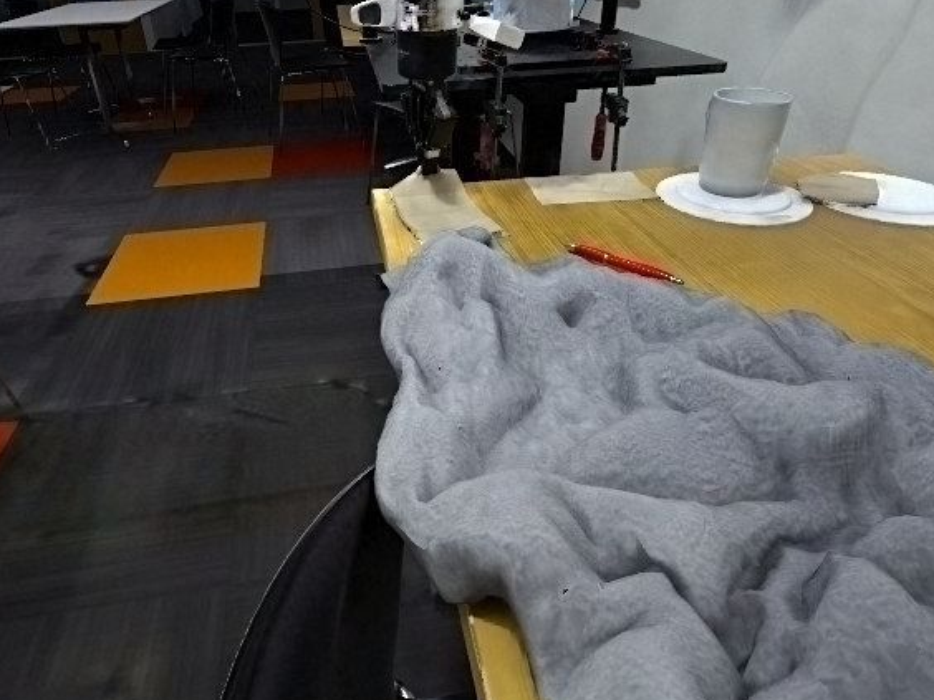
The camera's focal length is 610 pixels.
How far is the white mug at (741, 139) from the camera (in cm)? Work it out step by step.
Actual size ≈ 14.6 cm
Edge pixels: (727, 196), (754, 88)
Size in pixels = √((754 − 727)² + (196 − 88)²) = 111 px
Depth = focal length × actual size / size in pixels = 610 × 14.6 / 111 = 80.2 cm
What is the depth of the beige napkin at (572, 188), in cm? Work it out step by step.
Actual size ≈ 16.2 cm
Edge pixels: (531, 191), (645, 185)
Size in pixels = √((645 − 531)² + (191 − 185)²) = 114 px
Depth = focal length × actual size / size in pixels = 610 × 16.2 / 114 = 86.7 cm
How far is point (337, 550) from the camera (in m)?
0.358
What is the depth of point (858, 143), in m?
1.133
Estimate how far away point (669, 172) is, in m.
0.906
